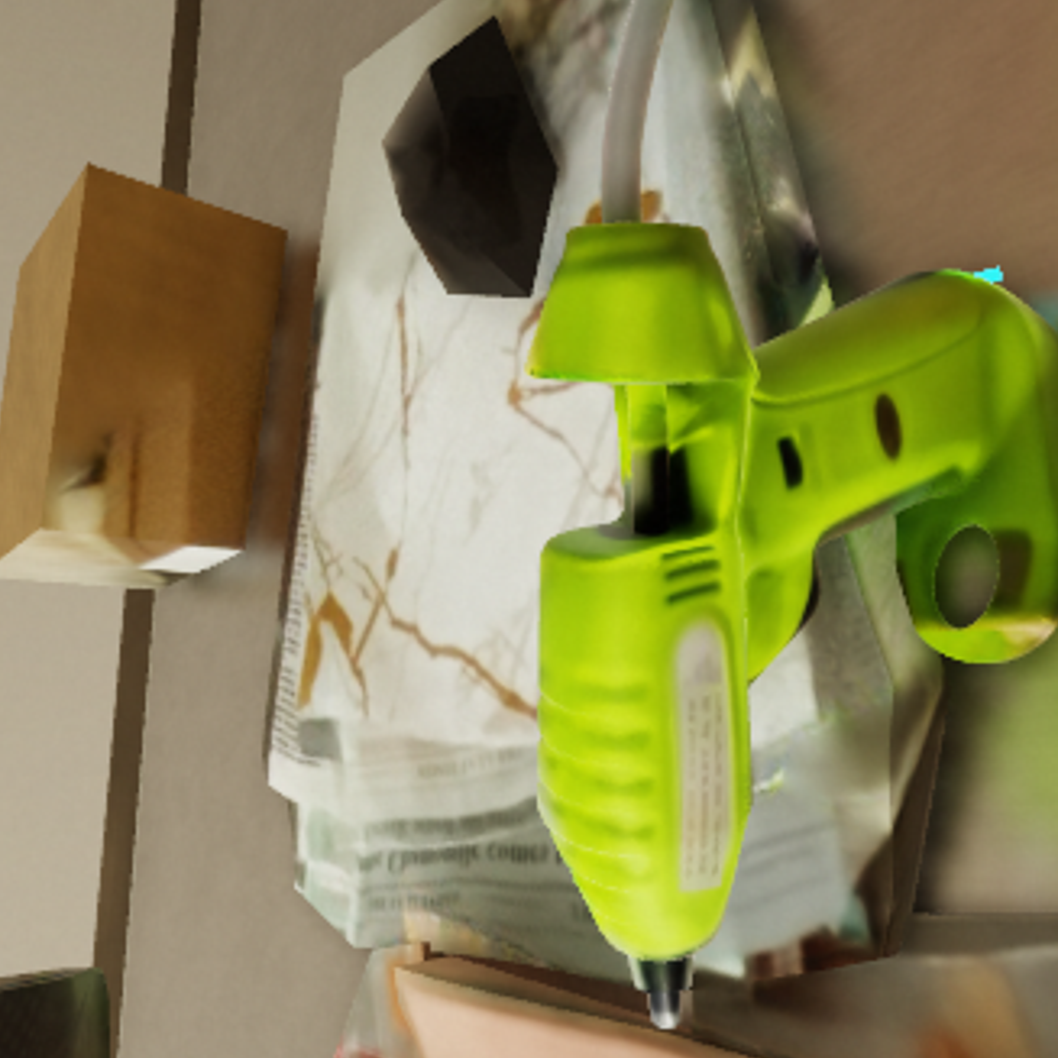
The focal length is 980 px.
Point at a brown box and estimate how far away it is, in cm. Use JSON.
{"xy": [189, 360], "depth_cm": 60.2}
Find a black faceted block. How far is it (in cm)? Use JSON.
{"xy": [483, 150], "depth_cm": 37.7}
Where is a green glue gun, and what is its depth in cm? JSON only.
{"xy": [881, 386], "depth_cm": 21.4}
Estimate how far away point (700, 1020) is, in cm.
30.2
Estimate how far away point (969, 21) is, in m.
0.28
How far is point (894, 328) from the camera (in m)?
0.22
